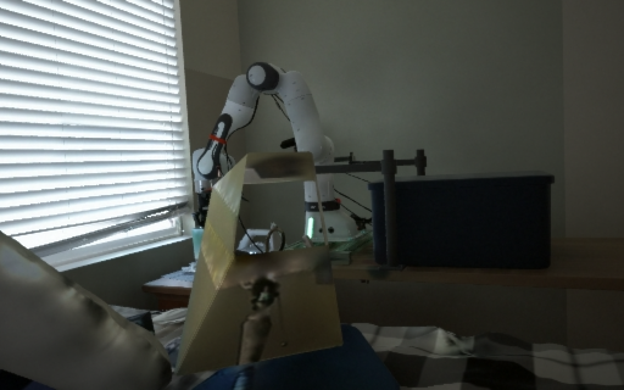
How far off is the spot at (351, 194) from whoever took this picture? No need to be exact. Tell me briefly.

Maybe 2.3 m.

Camera distance of the spot at (414, 11)? No need to be exact. Tell me briefly.

Looks like 2.1 m.

I need to know: is the spot at (357, 98) over 5 m from the camera? (Y/N)

N

Do you think the spot at (251, 3) or the spot at (555, 84) is closer to the camera? Tell me briefly.

The nearer one is the spot at (555, 84).

Which is the more distant of the spot at (568, 172) and the spot at (438, 266)? Tell me briefly.

Farther: the spot at (568, 172)

